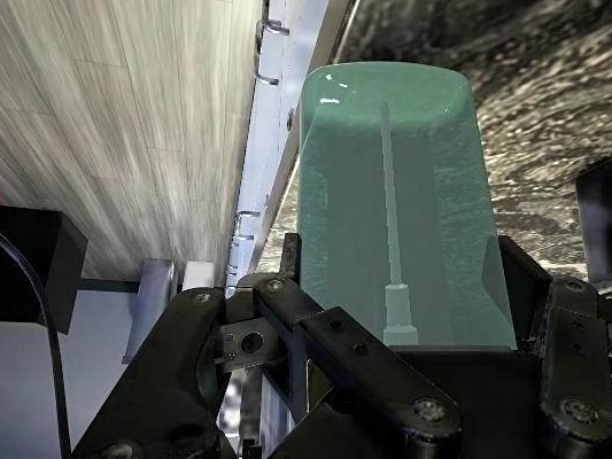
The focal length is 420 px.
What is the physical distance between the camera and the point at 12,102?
1513 millimetres

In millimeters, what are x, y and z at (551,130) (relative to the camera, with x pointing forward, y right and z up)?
(221, 132, 53)

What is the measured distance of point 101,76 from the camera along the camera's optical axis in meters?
1.377

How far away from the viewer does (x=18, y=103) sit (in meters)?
1.518

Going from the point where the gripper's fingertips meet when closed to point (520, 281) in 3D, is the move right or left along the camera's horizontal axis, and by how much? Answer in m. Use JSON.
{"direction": "right", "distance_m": 0.035}

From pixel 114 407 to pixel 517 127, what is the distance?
0.729ft

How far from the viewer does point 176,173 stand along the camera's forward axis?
194.7 centimetres

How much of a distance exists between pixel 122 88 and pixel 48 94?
0.863 ft

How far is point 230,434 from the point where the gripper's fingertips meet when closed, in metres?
1.281

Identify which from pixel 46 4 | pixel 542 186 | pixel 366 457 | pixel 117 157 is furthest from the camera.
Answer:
pixel 117 157

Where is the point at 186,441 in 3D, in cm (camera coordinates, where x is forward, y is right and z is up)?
(7.0, -2.0, -3.5)

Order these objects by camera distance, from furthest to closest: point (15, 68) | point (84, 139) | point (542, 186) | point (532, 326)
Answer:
point (84, 139) > point (15, 68) > point (542, 186) > point (532, 326)

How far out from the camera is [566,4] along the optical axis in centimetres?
15.1

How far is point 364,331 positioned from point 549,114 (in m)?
0.181

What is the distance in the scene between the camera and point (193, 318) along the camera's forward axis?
10.2 cm

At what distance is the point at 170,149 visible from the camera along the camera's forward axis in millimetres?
1763

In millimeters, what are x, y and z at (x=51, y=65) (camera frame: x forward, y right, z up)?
(1342, -785, 505)

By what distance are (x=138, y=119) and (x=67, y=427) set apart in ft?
5.086

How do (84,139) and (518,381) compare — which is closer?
(518,381)

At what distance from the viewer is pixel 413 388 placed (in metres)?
0.075

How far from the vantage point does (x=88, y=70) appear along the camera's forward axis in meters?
1.355

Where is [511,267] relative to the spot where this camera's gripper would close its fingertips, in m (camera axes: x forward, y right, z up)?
(-0.030, 0.035, -0.005)

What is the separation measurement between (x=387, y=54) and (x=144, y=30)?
4.040ft

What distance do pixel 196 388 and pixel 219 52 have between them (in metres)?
1.328

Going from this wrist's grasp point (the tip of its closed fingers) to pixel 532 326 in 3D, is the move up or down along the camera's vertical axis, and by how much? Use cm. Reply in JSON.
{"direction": "down", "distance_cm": 2.3}

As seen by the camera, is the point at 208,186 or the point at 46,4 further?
the point at 208,186
